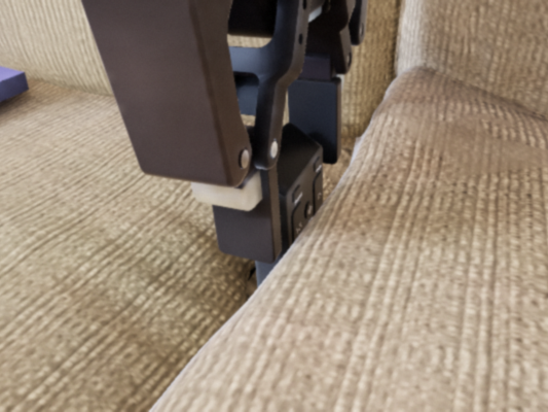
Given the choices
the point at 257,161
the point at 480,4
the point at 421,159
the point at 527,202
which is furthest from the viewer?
the point at 480,4

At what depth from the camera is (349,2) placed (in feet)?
0.56

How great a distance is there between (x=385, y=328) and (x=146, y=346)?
0.298 feet

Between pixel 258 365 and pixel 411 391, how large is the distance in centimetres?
3.6

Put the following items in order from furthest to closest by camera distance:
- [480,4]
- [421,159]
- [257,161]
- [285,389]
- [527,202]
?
[480,4] → [421,159] → [527,202] → [257,161] → [285,389]

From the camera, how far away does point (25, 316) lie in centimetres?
17.0

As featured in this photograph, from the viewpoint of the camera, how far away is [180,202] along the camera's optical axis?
0.764ft

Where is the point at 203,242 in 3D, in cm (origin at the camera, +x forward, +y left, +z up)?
(22.0, 3.1, -1.6)

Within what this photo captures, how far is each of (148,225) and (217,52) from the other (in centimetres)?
12.7

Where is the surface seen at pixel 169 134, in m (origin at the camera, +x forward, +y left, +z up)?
(0.116, 0.024, 0.017)

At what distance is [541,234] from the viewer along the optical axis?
0.511 ft

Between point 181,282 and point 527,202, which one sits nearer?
point 527,202

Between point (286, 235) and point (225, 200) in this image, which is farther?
point (286, 235)

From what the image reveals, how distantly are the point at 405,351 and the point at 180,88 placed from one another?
8.2cm

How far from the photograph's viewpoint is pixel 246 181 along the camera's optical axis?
14.2 cm

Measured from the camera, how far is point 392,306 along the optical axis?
0.446ft

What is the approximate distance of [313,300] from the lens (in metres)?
0.14

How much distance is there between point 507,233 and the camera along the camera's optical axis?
0.513 feet

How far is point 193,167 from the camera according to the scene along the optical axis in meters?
0.12

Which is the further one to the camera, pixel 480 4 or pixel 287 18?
pixel 480 4

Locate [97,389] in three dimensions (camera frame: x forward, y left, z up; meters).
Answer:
(0.161, 0.057, -0.059)

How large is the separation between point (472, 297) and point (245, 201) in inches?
2.64

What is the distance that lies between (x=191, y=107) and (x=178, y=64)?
0.033 feet
